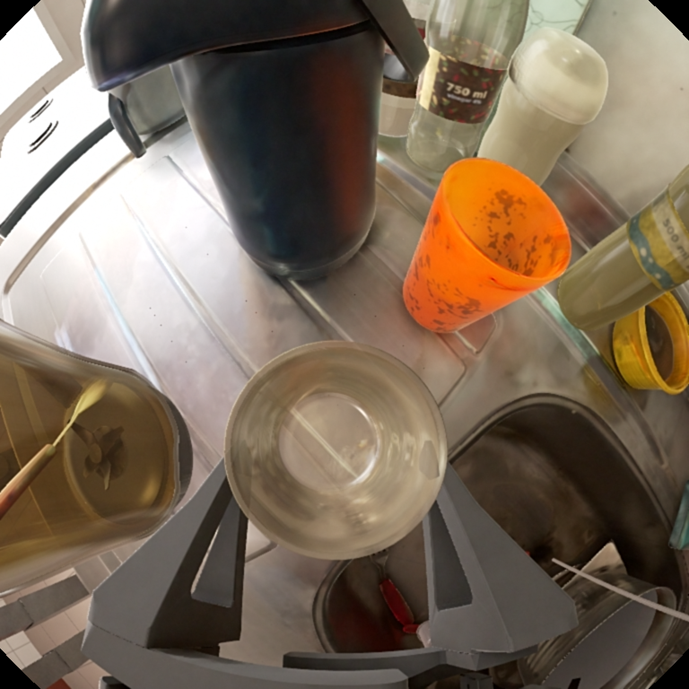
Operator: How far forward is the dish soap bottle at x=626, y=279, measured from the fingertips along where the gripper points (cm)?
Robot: 8.5
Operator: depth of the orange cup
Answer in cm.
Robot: 20.9
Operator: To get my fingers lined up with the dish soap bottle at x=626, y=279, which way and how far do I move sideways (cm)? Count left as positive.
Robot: -19.7
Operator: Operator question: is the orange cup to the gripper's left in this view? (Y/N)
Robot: N.
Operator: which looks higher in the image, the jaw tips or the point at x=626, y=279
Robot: The point at x=626, y=279.
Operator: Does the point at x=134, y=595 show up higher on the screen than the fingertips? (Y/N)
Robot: N.
